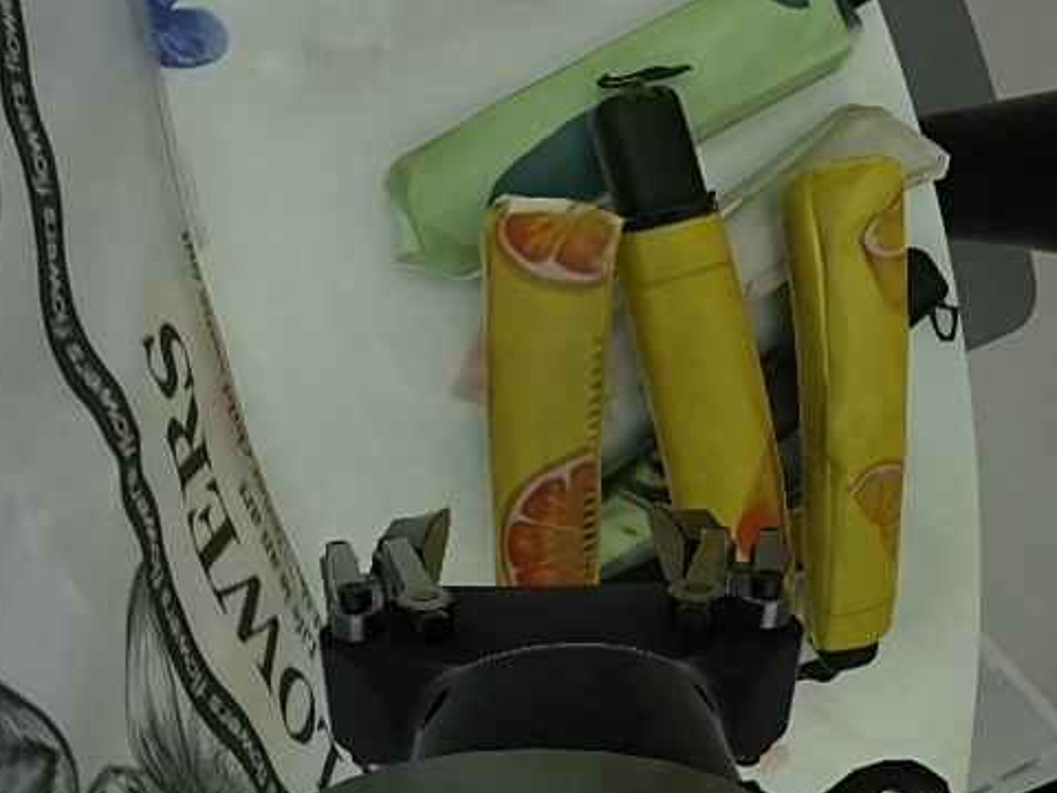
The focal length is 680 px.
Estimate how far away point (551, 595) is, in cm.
13.7
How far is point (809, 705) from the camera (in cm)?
38.8
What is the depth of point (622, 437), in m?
0.36
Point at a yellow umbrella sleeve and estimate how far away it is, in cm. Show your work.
Position in the image: (551, 463)
Endpoints: (484, 388), (605, 396)
Span in the image = sqrt((605 - 484)^2 + (396 - 388)^2) = 121 px
True span: about 4.6 cm
Distance = focal length * true span / span in the image = 680 * 4.6 / 121 = 25.9 cm
